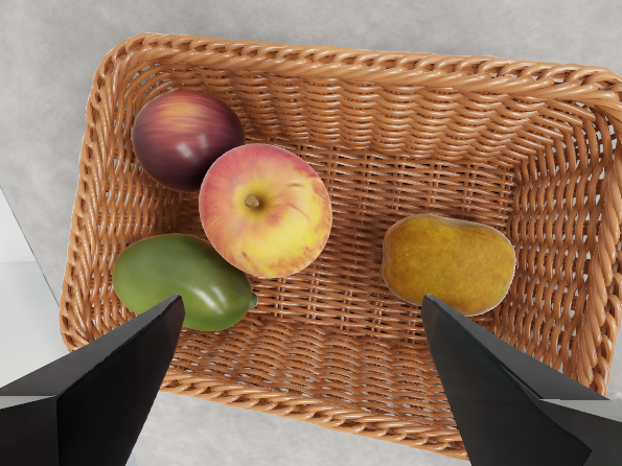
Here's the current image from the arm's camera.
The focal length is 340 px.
The scene depth at the dark red fruit at (189, 143) is 0.187 m.
The scene depth at the yellowish brown fruit at (452, 260) is 0.174 m.
The scene depth at pixel (292, 422) is 0.246 m.
The scene depth at pixel (532, 223) is 0.200 m.
The scene depth at pixel (198, 179) is 0.200 m.
The yellowish brown fruit at (452, 260) lies to the gripper's right.
To point straight at the dark red fruit at (189, 143), the robot's hand shifts in its camera picture up.
